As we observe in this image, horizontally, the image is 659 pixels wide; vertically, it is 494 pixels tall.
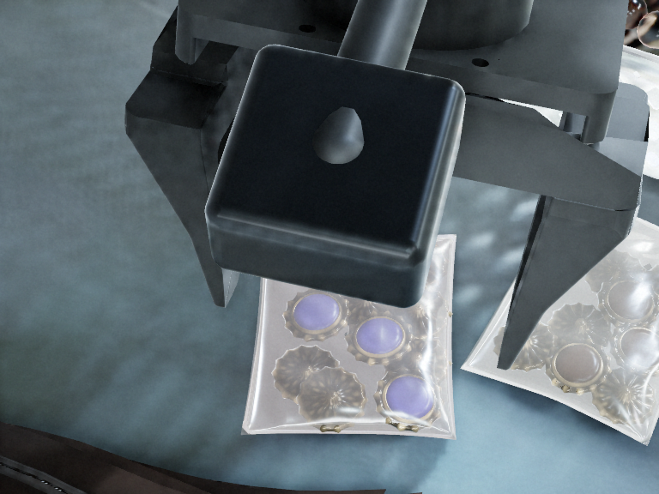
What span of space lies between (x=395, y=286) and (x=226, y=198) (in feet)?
0.115

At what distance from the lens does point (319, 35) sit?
0.329m

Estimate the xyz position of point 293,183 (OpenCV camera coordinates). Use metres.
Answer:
(-0.007, -0.012, 0.267)

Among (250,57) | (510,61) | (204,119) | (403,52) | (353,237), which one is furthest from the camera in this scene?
(250,57)

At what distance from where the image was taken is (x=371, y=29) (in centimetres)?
29.2

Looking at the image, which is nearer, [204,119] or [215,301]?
[204,119]

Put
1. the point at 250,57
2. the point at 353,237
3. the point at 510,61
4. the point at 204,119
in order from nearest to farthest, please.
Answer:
the point at 353,237 → the point at 510,61 → the point at 204,119 → the point at 250,57

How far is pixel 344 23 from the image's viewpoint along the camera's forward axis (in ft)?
1.089

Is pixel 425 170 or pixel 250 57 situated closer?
pixel 425 170

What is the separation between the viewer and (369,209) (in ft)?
0.867

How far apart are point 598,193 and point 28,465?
0.562 feet

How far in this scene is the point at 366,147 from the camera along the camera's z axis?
271 mm

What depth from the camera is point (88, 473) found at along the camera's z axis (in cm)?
39.2

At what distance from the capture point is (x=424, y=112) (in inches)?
10.80

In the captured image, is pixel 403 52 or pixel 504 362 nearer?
pixel 403 52

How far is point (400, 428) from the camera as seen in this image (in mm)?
410

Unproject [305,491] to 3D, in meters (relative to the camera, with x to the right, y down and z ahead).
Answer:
(-0.006, 0.067, 0.397)

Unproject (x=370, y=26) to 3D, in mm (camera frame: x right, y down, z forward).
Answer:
(8, -44, 293)

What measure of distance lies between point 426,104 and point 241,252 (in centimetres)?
4.5

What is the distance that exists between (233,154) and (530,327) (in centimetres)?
13.4

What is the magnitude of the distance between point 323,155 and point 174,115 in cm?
9.0

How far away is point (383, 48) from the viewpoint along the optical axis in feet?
0.947
